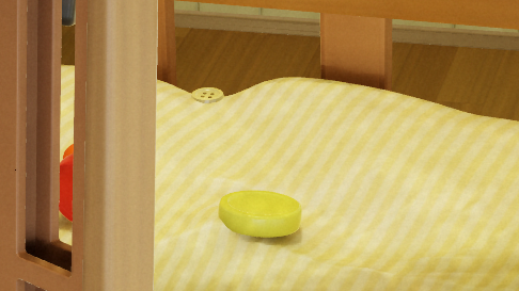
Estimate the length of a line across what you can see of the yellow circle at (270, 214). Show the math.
Real span: about 3.2 cm
Edge pixels: (218, 209), (301, 217)
Apparent span = sqrt((301 - 218)^2 + (217 - 209)^2) = 83 px
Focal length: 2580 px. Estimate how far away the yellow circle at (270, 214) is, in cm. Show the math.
Distance = focal length * real span / apparent span = 2580 * 3.2 / 83 = 99.5 cm
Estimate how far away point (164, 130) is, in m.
1.088
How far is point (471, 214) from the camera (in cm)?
100.4
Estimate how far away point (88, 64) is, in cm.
66.3
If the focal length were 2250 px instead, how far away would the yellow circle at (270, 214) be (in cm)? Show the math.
Distance = focal length * real span / apparent span = 2250 * 3.2 / 83 = 86.7 cm
